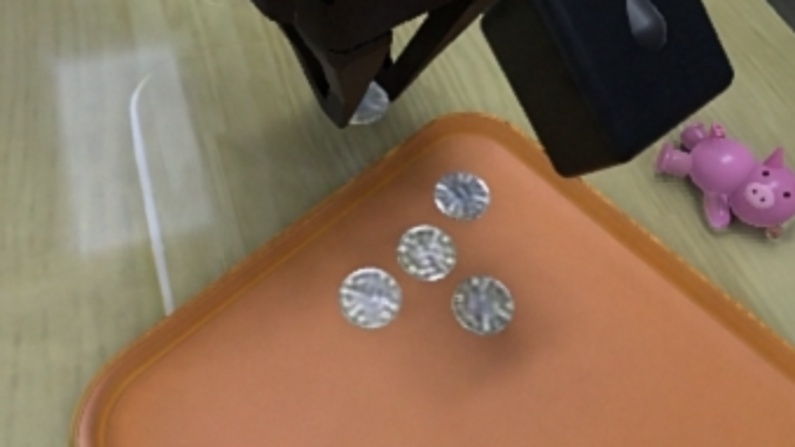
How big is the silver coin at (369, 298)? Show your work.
Actual span: about 2.5 cm
Opposite edges: (339, 298), (402, 298)
Span in the image = 402 - 339 = 63 px
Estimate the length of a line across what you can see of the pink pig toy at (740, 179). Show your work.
Actual span: about 6.2 cm
Opposite edges: (686, 128), (785, 221)
Span in the image = sqrt((785 - 686)^2 + (221 - 128)^2) = 136 px
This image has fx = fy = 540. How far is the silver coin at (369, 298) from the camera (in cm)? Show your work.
Depth = focal length * actual span / span in the image = 540 * 2.5 / 63 = 21.4 cm
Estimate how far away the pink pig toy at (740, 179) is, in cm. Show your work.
Depth = focal length * actual span / span in the image = 540 * 6.2 / 136 = 24.6 cm
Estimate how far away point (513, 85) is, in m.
0.119
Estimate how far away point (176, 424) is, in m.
0.187
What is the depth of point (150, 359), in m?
0.194
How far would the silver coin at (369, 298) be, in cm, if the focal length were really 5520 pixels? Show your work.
Depth = focal length * actual span / span in the image = 5520 * 2.5 / 63 = 219.0 cm
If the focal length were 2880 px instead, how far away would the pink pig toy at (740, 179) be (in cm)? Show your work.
Depth = focal length * actual span / span in the image = 2880 * 6.2 / 136 = 131.3 cm
